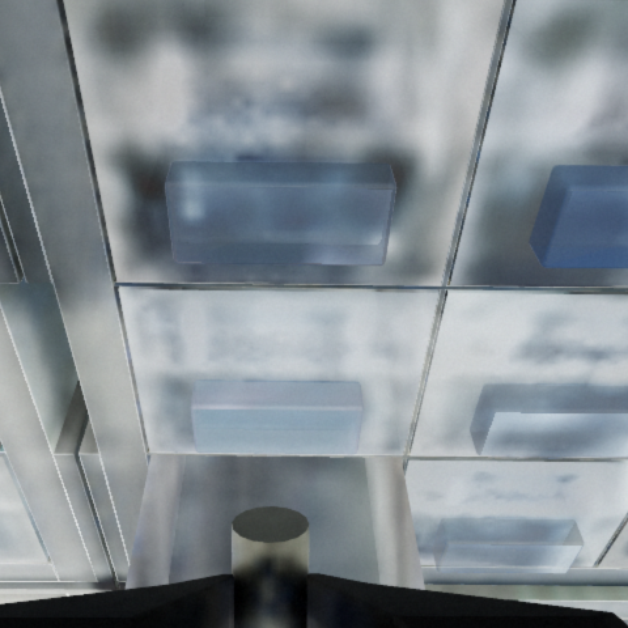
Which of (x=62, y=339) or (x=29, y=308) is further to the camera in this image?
(x=62, y=339)

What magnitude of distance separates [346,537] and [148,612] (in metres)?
0.147

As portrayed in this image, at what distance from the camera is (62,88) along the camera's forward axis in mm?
89

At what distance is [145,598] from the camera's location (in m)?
0.063

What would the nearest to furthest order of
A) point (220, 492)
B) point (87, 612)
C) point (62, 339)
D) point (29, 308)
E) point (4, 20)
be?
point (87, 612)
point (4, 20)
point (29, 308)
point (62, 339)
point (220, 492)

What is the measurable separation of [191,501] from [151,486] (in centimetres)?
4.9

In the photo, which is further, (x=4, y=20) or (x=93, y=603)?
(x=4, y=20)

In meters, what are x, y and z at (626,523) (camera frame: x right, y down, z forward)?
(0.083, 0.056, 0.174)

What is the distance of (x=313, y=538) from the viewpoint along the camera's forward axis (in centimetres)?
18.9

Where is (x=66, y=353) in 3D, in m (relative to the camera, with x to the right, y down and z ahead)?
(-0.063, 0.010, 0.154)

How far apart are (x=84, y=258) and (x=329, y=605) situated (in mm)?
70

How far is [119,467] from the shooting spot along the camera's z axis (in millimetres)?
151

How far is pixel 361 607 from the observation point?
6.0 centimetres

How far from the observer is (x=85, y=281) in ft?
0.372

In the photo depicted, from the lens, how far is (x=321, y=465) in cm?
20.9

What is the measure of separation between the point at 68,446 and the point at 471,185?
0.110 m

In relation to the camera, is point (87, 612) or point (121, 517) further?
point (121, 517)

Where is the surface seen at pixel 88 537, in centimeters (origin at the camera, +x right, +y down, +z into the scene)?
(-6.2, 6.1, 17.1)

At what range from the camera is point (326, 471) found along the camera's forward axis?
207mm

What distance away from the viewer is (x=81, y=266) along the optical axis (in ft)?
0.364

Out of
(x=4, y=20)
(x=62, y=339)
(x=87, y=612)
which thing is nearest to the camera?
(x=87, y=612)

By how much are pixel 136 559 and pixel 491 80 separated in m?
0.117

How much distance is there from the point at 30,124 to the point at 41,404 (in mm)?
69
